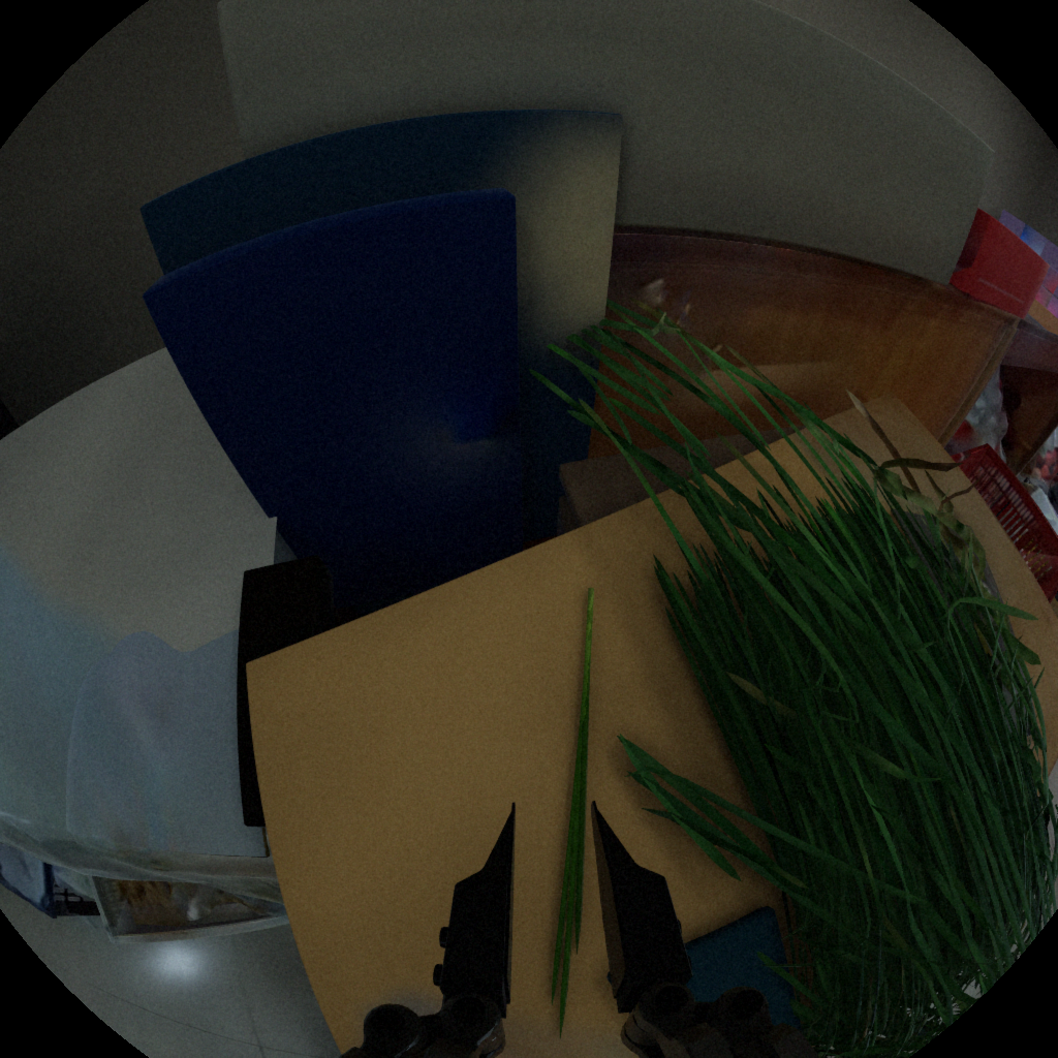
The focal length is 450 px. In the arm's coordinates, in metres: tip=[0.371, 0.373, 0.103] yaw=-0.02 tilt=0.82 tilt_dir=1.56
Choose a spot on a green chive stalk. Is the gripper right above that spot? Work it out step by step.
Green chive stalk: at (577, 849)
Where the gripper would land: (544, 807)
Error right in the picture ≈ 0.015 m
Error up in the picture ≈ -0.022 m
Picture right, in the arm's axes = (cos(yaw), sin(yaw)) = (cos(-0.02), sin(-0.02)) = (1.000, -0.020)
Picture up, in the arm's axes = (-sin(yaw), cos(yaw)) = (0.020, 1.000)
Move = error right * picture right + error up * picture up = 0.015 * (1.000, -0.020) + (-0.022) * (0.020, 1.000) = (0.015, -0.022) m
Goal = tip + move = (0.371, 0.373) + (0.015, -0.022) = (0.386, 0.351) m
Distance to move = sqrt(0.015^2 + (-0.022)^2) = 0.027 m
Lined up (within 0.02 m)? 0.027 >= 0.02, so no
